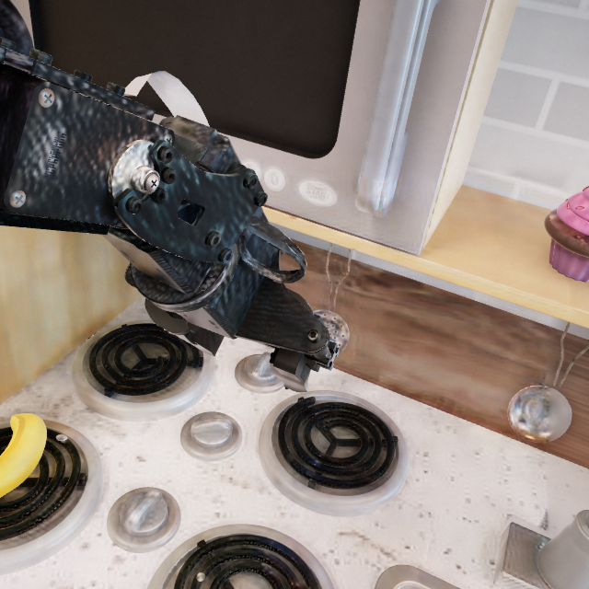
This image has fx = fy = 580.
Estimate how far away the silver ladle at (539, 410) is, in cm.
52.9
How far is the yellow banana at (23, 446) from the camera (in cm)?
44.8
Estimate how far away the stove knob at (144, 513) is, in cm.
41.4
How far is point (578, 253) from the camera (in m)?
0.319
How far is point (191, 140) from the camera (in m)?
0.187
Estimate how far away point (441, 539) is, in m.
0.463
